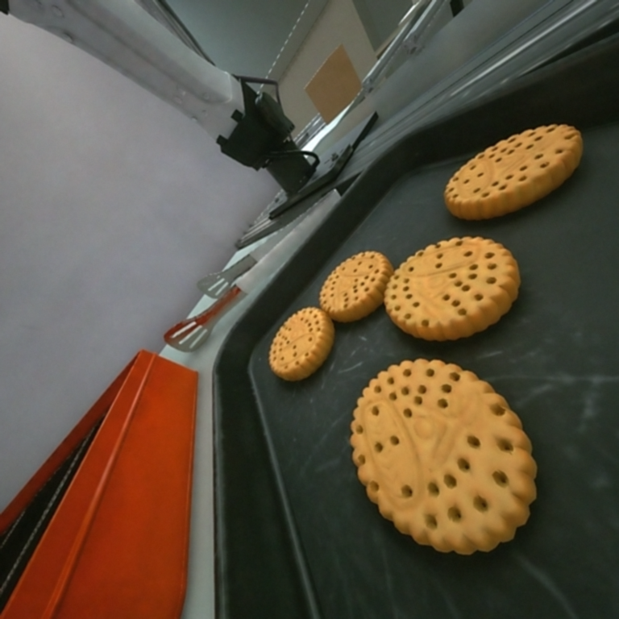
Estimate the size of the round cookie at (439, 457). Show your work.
Actual span ≈ 4.5 cm
Edges: (368, 495), (518, 417)
Span in the image = √((518 - 368)² + (495 - 417)²) = 169 px
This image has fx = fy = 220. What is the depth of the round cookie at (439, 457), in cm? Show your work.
Depth = focal length × actual span / span in the image = 220 × 4.5 / 169 = 5.9 cm
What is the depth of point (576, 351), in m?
0.061
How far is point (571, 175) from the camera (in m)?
0.091
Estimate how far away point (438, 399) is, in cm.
6.7
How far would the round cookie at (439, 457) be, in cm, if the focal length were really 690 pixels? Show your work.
Depth = focal length × actual span / span in the image = 690 × 4.5 / 169 = 18.4 cm
